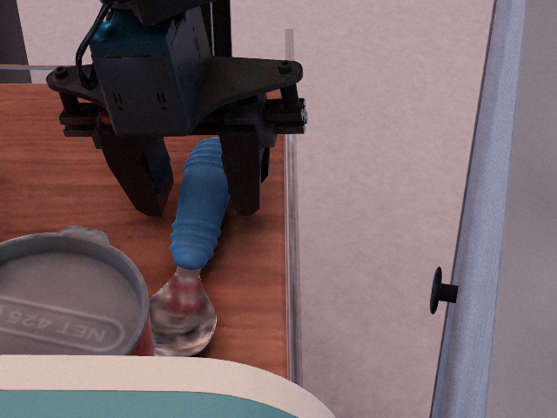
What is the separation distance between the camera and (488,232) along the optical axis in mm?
279

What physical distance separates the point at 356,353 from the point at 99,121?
3.086ft

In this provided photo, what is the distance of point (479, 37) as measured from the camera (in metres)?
1.806

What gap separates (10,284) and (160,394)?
141mm

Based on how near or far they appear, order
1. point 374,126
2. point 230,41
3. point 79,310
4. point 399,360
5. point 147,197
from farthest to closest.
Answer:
point 374,126 > point 399,360 > point 230,41 > point 147,197 > point 79,310

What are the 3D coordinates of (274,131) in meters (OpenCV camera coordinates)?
(-0.002, -0.030, 0.442)

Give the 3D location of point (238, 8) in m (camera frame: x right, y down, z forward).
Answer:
(-0.067, -0.330, 1.866)

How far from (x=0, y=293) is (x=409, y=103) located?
137.1 cm

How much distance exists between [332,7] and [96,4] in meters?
0.390

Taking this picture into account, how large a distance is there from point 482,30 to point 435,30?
7.5cm

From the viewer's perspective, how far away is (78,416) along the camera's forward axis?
0.757 feet

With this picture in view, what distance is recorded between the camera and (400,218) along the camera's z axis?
1513 mm

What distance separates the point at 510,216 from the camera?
8.34 inches

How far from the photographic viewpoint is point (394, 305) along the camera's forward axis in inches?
55.23

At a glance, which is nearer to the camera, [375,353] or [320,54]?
[375,353]

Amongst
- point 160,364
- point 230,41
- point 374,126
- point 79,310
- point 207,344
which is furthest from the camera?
point 374,126

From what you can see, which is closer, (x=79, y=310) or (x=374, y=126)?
(x=79, y=310)

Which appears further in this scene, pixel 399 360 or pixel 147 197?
pixel 399 360

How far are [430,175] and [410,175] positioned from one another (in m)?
0.028

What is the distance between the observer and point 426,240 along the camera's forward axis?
148.3 centimetres

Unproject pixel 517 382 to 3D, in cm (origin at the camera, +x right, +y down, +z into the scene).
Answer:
(3.9, 2.8, 18.4)

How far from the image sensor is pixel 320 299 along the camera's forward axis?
1.410 metres

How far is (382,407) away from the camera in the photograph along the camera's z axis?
50.90 inches
